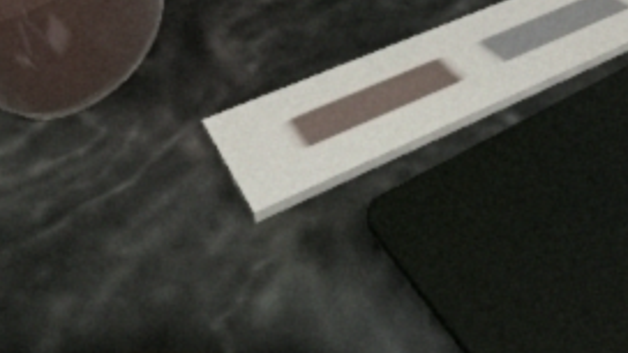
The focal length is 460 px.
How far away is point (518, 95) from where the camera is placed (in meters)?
0.163

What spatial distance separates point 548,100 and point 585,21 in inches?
1.56

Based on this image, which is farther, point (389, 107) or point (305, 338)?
point (389, 107)

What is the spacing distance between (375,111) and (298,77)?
0.034 metres

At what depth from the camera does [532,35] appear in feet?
0.584

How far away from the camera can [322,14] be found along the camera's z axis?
19.2 centimetres

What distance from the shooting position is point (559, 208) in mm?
136

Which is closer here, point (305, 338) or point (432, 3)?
point (305, 338)

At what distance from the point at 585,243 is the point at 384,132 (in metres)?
0.065

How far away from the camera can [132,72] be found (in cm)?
17.0

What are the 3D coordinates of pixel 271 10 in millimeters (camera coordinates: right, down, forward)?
(-18, -67, 193)

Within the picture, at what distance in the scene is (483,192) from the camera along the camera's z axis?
0.139m

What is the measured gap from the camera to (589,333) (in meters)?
0.115

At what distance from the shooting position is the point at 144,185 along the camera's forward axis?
14.1 centimetres

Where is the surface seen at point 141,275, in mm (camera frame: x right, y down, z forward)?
(-49, 28, 123)

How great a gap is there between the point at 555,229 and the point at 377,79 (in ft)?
0.241

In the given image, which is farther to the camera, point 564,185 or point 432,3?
point 432,3

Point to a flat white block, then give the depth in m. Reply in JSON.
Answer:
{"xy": [525, 40], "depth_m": 0.177}
